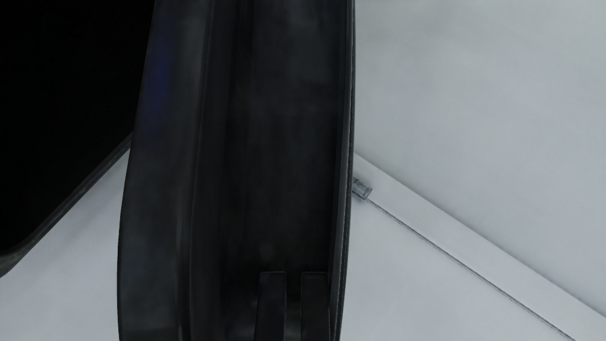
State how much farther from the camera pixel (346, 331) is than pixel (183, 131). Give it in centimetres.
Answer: 55
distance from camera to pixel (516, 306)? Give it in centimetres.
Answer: 68
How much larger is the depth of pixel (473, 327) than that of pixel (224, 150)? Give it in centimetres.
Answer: 52
